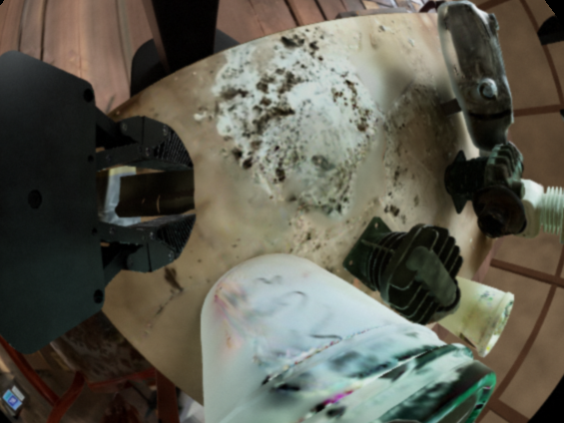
- I want to know how far the grey electric drill at (475, 43) is from the camera. Answer in inches. Digits only.
= 7.4
- I want to know how far the surface at (180, 10) is from the camera. Answer in inches. Digits only.
= 12.9
- I want to know how far the surface at (469, 318) is from the camera. Answer in inches. Digits only.
= 8.6
- I want to know how far the surface at (318, 326) is from the camera. Answer in inches. Digits only.
= 4.5
- I want to know how far the surface at (339, 372) is from the camera. Answer in inches. Digits only.
= 3.2
- I want to know how far the surface at (121, 206) is from the camera. Answer in inches. Digits only.
= 6.7
- How long would a straight line from the surface at (404, 384) to the grey electric drill at (475, 43) be? Answer in inches. Digits only.
= 15.2
- Has the surface at (93, 162) got more than 5 inches of space between it and the camera? Return a boolean.
= false
